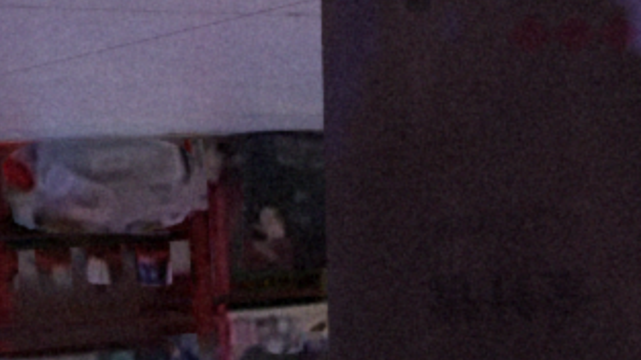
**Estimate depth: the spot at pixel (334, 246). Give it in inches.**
5.2

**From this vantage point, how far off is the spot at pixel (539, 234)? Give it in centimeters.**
13.1

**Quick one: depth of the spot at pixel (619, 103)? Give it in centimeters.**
13.3

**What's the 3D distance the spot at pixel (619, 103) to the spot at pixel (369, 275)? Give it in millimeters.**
27

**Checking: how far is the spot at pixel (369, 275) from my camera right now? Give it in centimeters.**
13.2

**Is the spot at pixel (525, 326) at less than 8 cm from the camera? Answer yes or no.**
No

